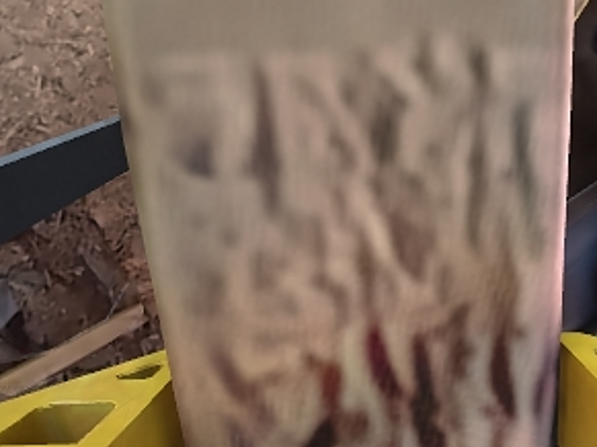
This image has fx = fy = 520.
Depth to the rough block at <351, 380>, please.
A: 5.9 in
B: 1.6 in
C: 3.1 in
D: 0.8 in
C

Using depth, how far is the rough block at <351, 380> from point <413, 281>?
A: 1.2 in
B: 0.7 in
B

So how far is point <450, 35> from point <343, 167> (inches)?
0.8 in

In three-dimensional space, how far apart are point <277, 234> and point <427, 359>?
A: 0.6 in
B: 1.2 in
B

In this picture, how far from the camera is point <556, 357>?
A: 3.1 in
B: 0.8 in
C: 0.4 in
D: 1.5 in
A

How far into the scene is point <427, 359>, counting from the camera?
A: 1.7 in
B: 3.0 in
B

How far apart, point to point, are point <556, 357> and point <511, 64>?
A: 1.8 in
B: 2.8 in
A

